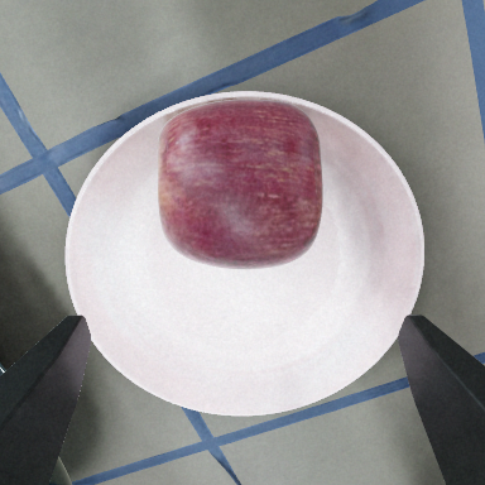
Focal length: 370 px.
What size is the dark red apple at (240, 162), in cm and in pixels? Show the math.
Physical size: about 6.7 cm
Endpoints: (240, 100), (240, 269)
Apparent size = 269 - 100 = 169 px
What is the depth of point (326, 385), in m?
0.234
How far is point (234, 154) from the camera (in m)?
0.132
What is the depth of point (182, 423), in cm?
28.0
